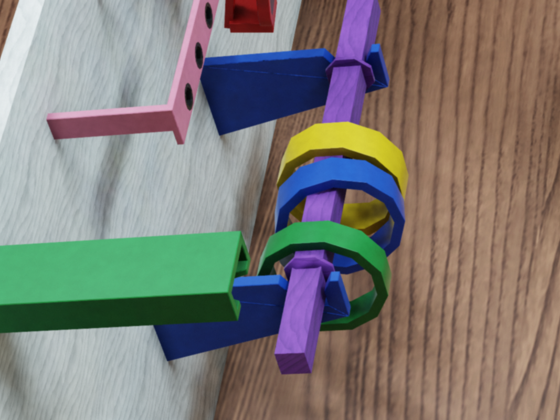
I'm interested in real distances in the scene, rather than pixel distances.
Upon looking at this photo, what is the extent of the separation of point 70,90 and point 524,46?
15.44 inches

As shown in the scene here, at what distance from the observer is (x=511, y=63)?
1445mm

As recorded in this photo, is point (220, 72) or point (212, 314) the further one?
point (220, 72)

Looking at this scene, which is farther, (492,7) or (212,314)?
(492,7)

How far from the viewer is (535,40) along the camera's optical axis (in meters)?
1.454

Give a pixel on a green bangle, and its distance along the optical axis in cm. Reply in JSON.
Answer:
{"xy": [324, 230], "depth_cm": 120.3}

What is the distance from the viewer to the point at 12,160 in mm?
1061

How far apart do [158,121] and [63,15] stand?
74mm

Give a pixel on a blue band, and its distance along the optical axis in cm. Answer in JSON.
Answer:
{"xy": [347, 173], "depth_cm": 122.8}

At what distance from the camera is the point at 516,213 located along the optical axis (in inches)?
53.57

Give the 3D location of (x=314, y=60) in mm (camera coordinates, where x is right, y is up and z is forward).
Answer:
(17, 74, 1299)

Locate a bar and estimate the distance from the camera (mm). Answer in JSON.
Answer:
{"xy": [305, 305], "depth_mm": 1179}

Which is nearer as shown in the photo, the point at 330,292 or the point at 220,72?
the point at 330,292

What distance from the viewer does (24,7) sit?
1.108 metres

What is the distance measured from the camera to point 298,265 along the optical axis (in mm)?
1195

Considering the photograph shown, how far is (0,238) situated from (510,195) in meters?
0.402

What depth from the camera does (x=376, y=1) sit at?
4.349 feet

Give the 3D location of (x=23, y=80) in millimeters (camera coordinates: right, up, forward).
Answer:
(-105, 53, 1079)

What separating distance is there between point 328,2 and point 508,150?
7.01 inches

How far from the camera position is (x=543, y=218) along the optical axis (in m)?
1.353
